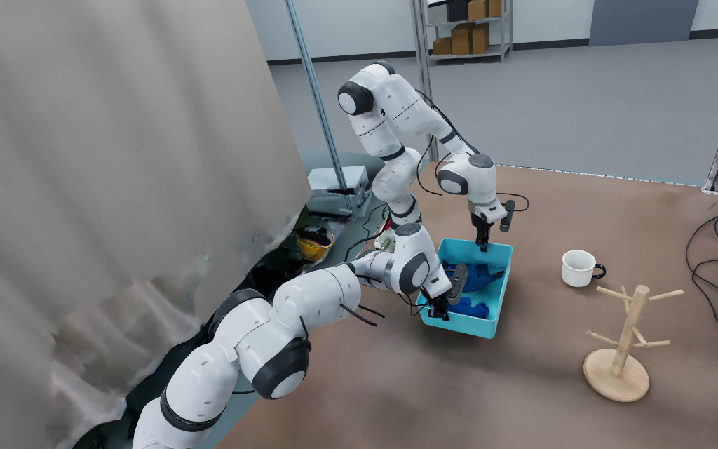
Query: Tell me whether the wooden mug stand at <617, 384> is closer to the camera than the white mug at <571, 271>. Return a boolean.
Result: true
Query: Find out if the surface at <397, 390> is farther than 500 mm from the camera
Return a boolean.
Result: true
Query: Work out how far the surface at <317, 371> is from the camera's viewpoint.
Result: 1274 mm
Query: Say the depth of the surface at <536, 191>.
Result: 1732 mm
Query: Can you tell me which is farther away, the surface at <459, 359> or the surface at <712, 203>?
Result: the surface at <712, 203>
